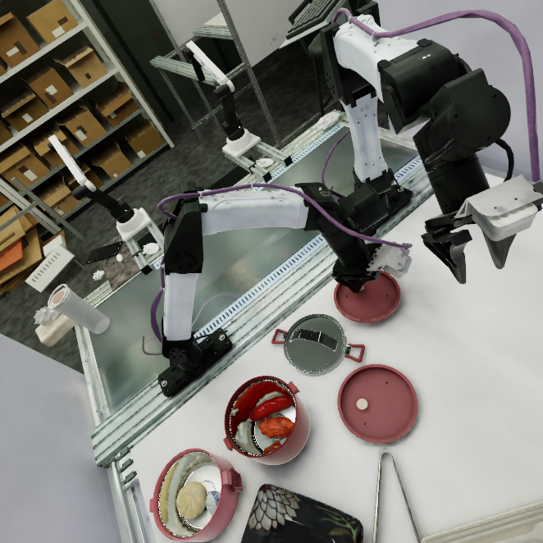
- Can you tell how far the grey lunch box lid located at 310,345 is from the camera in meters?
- 0.748 m
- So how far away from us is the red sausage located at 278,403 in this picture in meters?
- 0.681 m
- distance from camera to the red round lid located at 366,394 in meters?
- 0.656 m
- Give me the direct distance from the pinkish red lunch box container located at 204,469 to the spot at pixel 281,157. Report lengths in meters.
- 0.992 m
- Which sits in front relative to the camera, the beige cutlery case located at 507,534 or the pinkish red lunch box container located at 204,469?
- the beige cutlery case
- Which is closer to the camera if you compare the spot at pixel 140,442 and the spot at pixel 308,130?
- the spot at pixel 140,442
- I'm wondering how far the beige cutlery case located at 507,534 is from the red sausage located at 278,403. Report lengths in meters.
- 0.398 m
